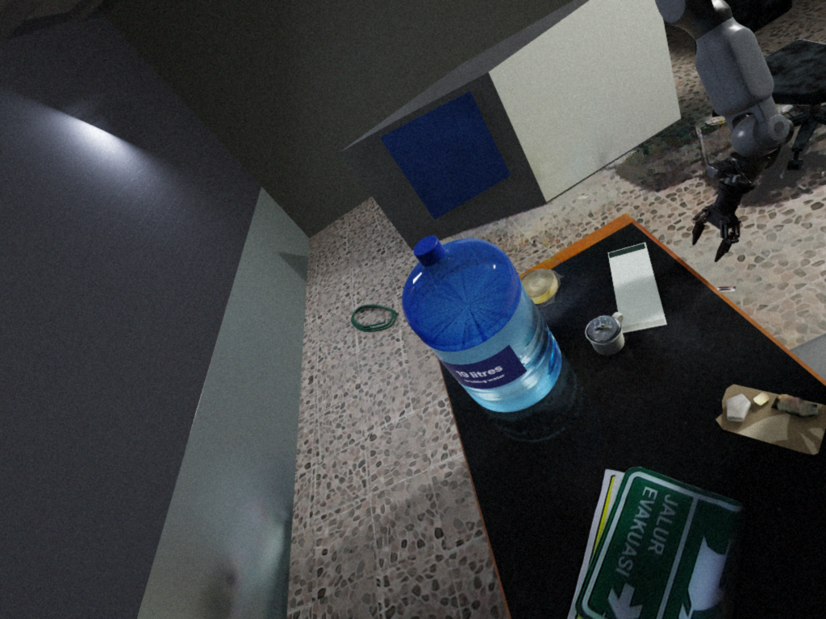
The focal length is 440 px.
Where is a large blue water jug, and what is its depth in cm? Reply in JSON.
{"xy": [511, 370], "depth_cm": 97.3}
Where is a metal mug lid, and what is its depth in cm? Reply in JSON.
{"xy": [609, 328], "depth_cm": 103.2}
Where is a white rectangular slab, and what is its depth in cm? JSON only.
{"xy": [627, 281], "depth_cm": 117.0}
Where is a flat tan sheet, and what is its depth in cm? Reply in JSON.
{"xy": [756, 420], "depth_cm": 81.8}
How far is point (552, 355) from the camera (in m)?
1.05
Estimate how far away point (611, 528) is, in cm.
83.1
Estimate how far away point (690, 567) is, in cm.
73.0
